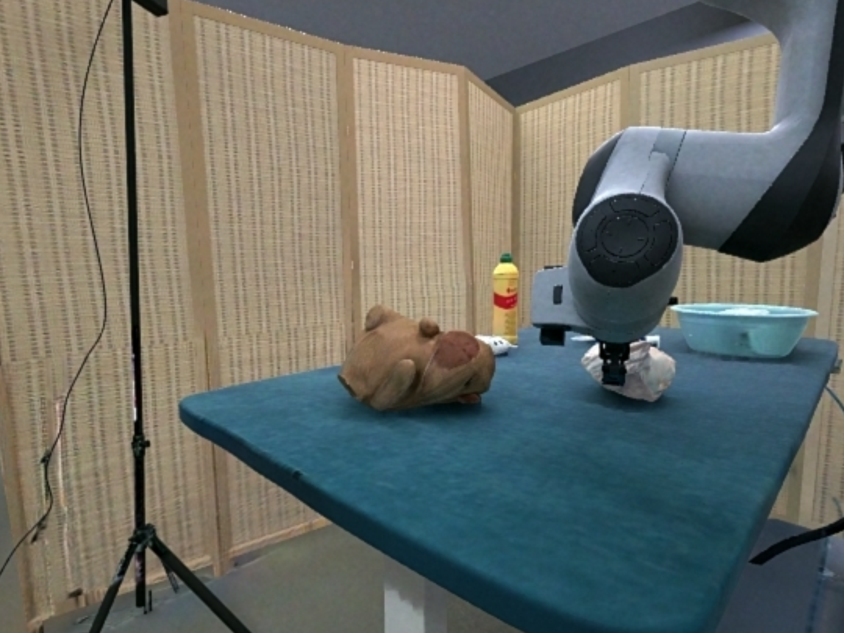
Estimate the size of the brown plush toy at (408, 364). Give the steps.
True size ≈ 19.8 cm
Endpoints: (351, 346), (487, 391)
Apparent size = √((487 - 351)² + (391 - 346)²) = 143 px
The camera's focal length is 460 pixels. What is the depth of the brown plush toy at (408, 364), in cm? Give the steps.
Distance from the camera = focal length × true size / apparent size = 460 × 19.8 / 143 = 63.7 cm
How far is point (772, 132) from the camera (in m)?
0.360
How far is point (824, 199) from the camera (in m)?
0.334
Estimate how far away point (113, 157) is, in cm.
120.3
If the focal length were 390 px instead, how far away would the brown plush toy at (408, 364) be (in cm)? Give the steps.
Distance from the camera = focal length × true size / apparent size = 390 × 19.8 / 143 = 54.0 cm
